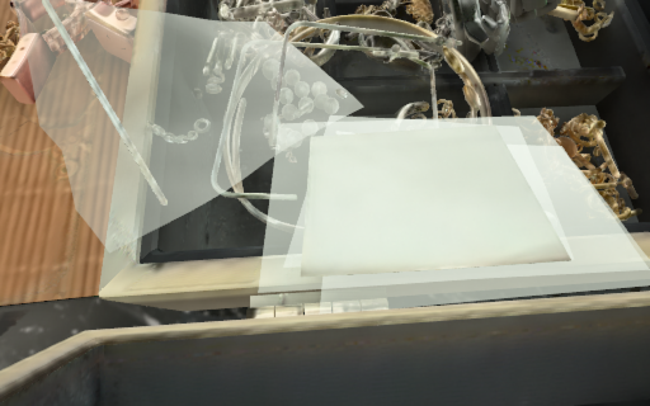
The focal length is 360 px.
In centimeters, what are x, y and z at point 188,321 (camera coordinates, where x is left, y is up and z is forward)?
(3.8, -3.3, 10.0)

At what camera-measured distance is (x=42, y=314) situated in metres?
0.10

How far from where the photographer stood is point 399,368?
0.169ft

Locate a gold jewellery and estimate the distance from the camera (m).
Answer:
[575, 128], 0.108 m

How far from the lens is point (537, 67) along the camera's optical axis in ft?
0.40

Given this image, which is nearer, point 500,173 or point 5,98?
point 500,173

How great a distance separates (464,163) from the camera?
0.227 feet

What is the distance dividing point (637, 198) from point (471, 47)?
0.07 meters

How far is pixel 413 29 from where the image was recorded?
0.331 feet

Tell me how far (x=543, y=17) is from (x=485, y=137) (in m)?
0.09

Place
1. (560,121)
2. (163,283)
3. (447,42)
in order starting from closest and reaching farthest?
(163,283), (447,42), (560,121)

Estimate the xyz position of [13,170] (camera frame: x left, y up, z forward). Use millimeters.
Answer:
(97, 10, 111)

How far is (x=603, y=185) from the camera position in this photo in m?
0.10

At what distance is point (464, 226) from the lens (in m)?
0.06

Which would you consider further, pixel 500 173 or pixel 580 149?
pixel 580 149

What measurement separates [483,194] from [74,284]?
0.354 ft

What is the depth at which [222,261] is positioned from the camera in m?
0.06

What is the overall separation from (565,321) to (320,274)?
37 mm

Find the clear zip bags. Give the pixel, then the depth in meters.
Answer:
(128, 104), 0.065 meters
